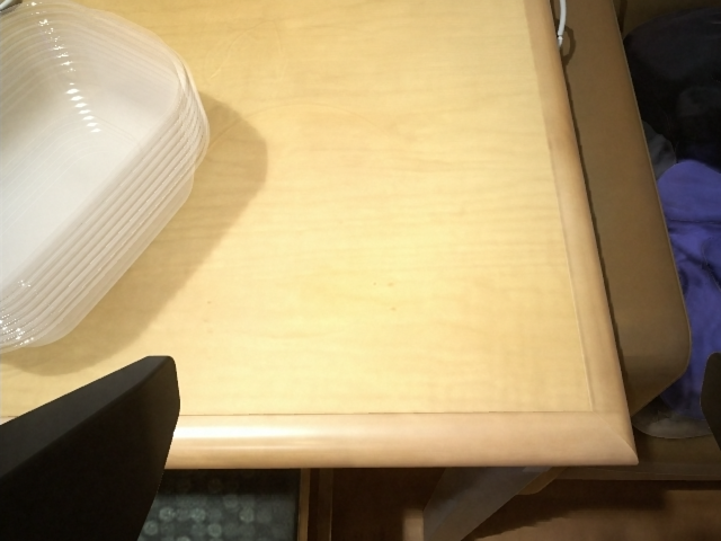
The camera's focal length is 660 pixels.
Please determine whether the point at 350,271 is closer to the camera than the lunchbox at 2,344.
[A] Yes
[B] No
B

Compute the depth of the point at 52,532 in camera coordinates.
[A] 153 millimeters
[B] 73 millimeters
B

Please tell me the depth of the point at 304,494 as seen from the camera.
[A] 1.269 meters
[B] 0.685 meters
B

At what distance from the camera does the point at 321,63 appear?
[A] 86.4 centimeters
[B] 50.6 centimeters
B

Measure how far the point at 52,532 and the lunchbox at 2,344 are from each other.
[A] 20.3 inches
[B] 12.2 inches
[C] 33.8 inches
B

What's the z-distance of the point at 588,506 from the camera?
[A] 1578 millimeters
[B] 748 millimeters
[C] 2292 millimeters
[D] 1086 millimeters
D

